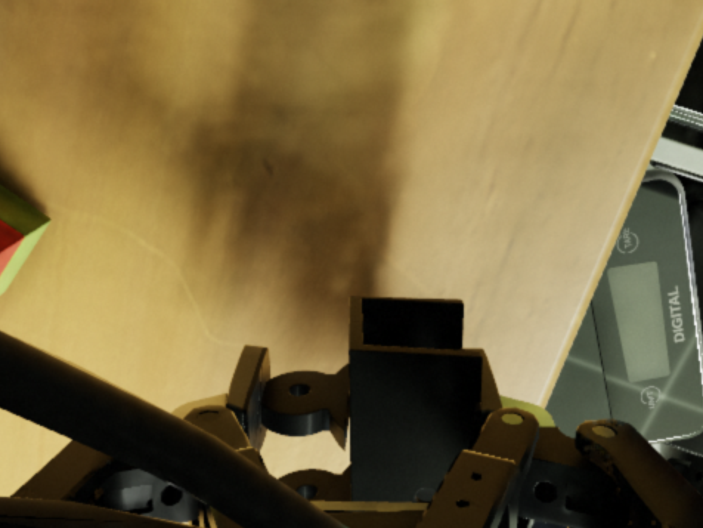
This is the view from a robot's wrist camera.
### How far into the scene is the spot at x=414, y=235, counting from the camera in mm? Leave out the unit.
248

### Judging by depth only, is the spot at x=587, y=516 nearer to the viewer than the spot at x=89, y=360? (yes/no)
Yes.

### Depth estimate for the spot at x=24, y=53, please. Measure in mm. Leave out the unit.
234

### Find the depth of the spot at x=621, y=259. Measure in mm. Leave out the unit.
360

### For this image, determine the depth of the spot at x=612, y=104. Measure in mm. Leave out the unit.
232

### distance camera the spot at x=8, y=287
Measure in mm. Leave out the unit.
259

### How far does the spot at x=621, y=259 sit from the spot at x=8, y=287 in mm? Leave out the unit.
263

